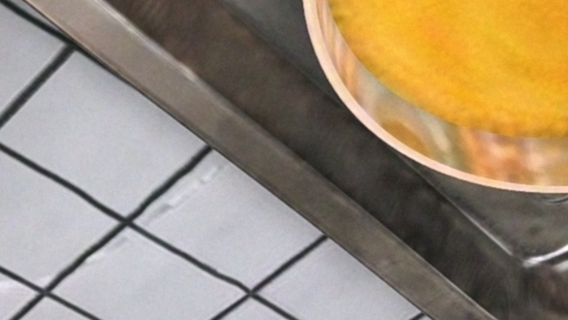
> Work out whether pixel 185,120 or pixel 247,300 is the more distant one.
pixel 247,300
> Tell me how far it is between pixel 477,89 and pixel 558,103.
approx. 1.8cm
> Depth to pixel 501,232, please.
approx. 33.0cm
